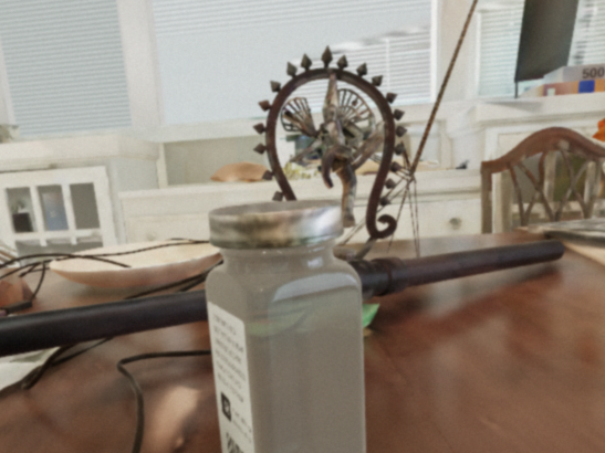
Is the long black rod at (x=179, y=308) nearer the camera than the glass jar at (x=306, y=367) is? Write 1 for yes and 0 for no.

0

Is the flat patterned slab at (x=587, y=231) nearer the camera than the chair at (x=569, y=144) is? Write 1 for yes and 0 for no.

1

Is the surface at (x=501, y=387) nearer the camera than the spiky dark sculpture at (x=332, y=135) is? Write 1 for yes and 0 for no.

1

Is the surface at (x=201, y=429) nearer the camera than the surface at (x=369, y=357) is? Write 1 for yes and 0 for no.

1

